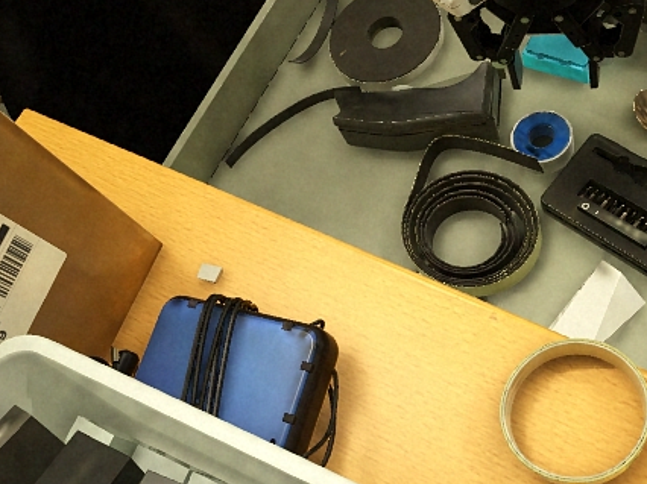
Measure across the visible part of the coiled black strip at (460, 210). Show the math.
True span ≈ 12.7 cm
Opposite edges: (410, 192), (542, 240)
Apparent span = √((542 - 410)² + (240 - 192)²) = 140 px
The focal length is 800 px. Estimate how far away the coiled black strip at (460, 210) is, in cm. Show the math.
Depth = focal length × true span / apparent span = 800 × 12.7 / 140 = 72.6 cm
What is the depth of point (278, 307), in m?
0.56
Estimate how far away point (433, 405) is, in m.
0.50
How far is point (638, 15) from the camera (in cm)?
55.7
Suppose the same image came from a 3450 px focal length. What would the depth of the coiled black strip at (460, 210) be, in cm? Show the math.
Depth = focal length × true span / apparent span = 3450 × 12.7 / 140 = 313.0 cm
